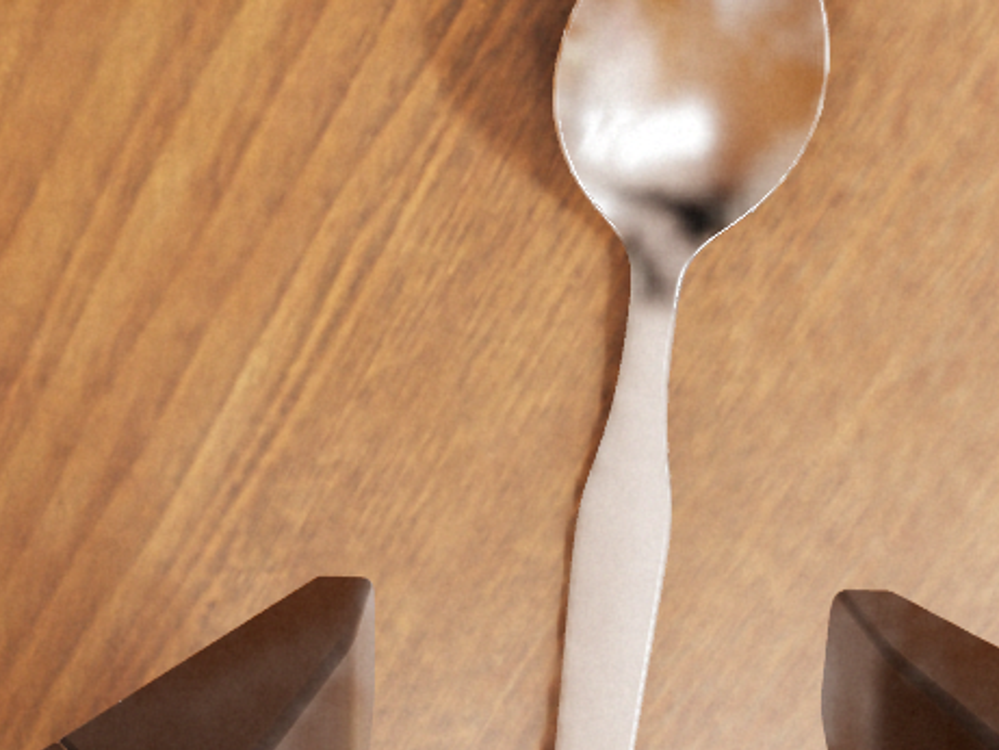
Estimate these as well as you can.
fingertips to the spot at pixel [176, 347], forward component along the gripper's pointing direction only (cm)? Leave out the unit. 6.8
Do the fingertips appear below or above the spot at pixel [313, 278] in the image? below
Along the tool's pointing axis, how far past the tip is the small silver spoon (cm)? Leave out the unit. 6.2
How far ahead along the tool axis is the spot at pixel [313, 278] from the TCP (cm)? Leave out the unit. 6.7
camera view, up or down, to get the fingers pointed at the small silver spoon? up
